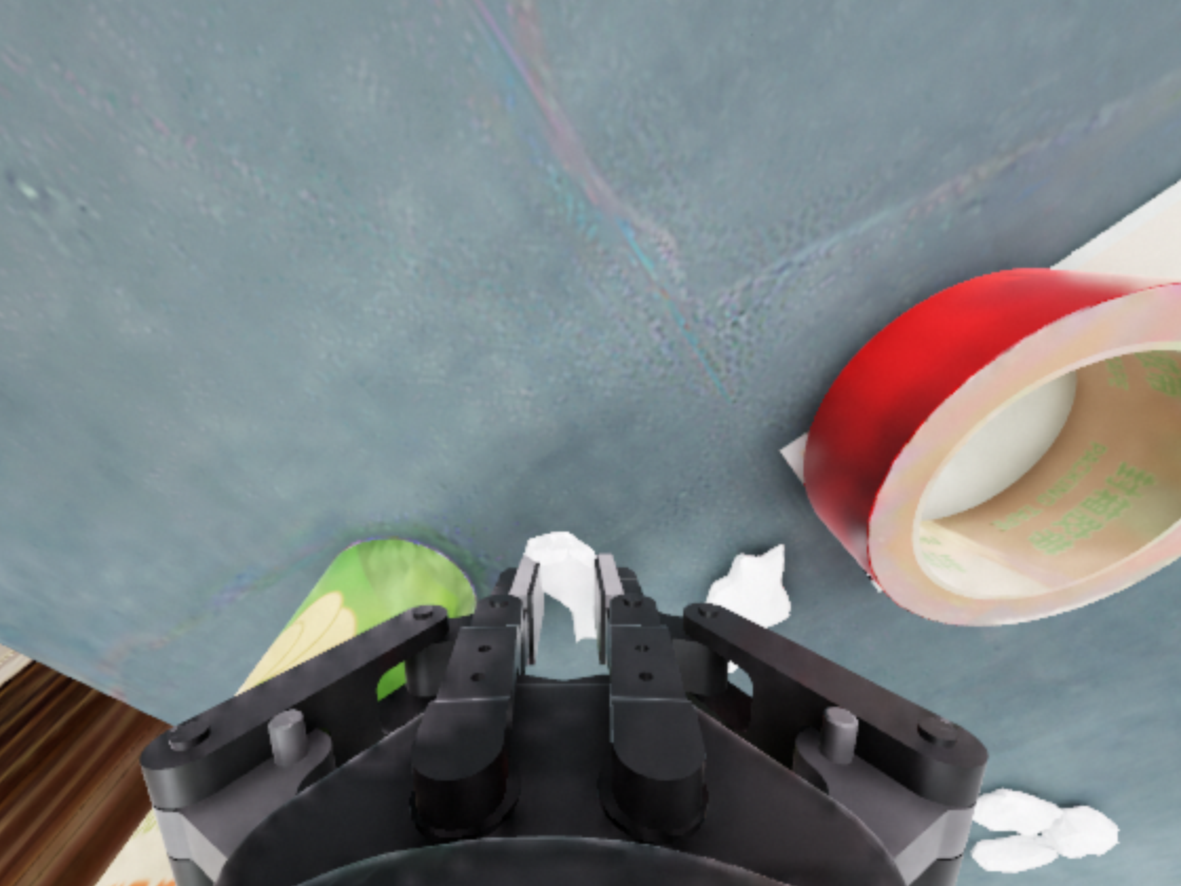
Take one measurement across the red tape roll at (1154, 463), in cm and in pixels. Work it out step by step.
Physical span ~ 11.1 cm
Opposite edges: (1023, 268), (1023, 622)
Apparent span = 622 - 268 = 354 px
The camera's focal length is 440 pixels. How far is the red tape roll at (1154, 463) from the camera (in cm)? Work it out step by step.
Depth = focal length * physical span / apparent span = 440 * 11.1 / 354 = 13.8 cm
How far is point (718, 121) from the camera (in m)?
0.120
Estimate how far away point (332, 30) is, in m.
0.111
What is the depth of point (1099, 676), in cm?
23.8
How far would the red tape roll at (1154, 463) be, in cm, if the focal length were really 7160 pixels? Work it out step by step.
Depth = focal length * physical span / apparent span = 7160 * 11.1 / 354 = 224.5 cm
